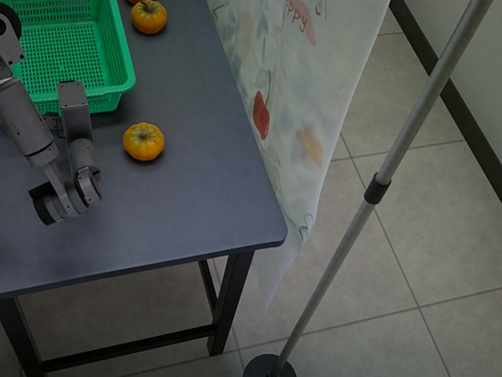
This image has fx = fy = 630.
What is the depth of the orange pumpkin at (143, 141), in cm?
124.4
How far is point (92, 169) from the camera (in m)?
0.988
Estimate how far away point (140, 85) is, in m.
1.371
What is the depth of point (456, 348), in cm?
194.9
